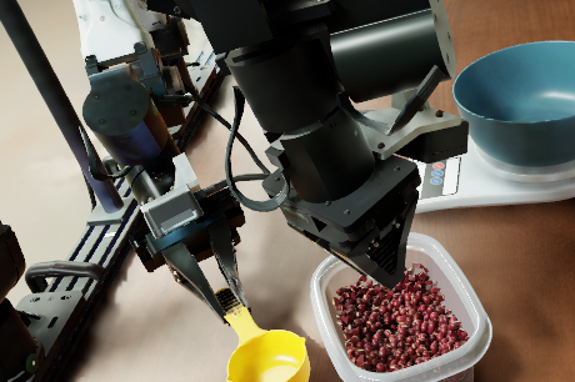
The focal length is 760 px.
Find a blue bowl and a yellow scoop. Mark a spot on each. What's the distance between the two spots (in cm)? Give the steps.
Blue bowl: at (564, 119), depth ≈ 68.1 cm
Yellow scoop: at (275, 373), depth ≈ 62.1 cm
Difference across the image ≈ 33.5 cm
Depth difference = 68.1 - 62.1 = 6.0 cm
Straight-line distance = √(difference across the image² + depth difference²) = √(33.5² + 6.0²) = 34.0 cm
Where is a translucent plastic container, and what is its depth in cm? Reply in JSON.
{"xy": [443, 376], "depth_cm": 52.6}
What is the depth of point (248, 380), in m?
0.620
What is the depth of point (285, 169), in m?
0.469
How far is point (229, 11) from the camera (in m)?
0.396
